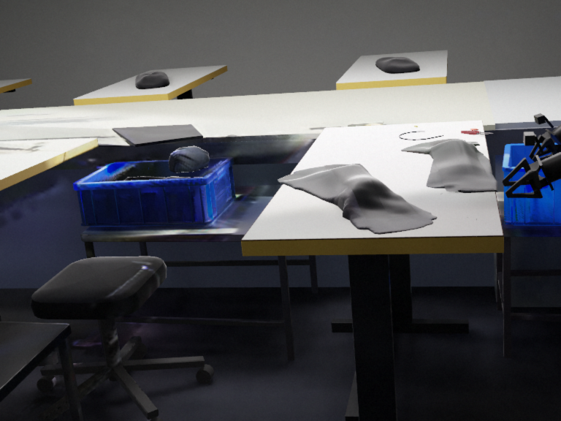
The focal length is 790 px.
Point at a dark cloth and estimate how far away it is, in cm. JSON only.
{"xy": [196, 155], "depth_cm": 300.5}
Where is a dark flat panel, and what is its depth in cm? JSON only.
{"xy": [137, 140], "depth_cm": 308.0}
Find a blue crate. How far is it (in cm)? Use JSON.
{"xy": [123, 201], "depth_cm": 283.9}
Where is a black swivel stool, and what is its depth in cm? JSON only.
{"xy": [90, 289], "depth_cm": 239.0}
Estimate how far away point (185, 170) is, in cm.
300.0
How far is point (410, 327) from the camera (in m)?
2.893
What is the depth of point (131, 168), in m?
3.138
